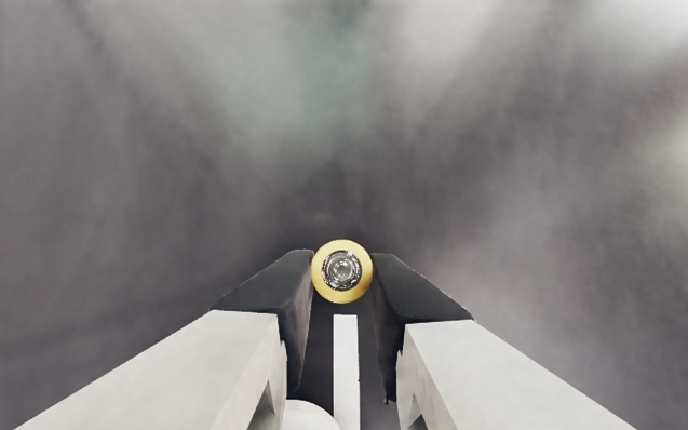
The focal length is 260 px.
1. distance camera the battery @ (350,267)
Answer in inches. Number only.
2.3
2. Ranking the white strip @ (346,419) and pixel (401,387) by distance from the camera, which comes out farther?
white strip @ (346,419)
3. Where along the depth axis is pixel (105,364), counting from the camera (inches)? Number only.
3.9
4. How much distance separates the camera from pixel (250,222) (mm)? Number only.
115
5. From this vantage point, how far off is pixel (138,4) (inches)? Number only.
6.1
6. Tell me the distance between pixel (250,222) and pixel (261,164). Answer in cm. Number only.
2.8
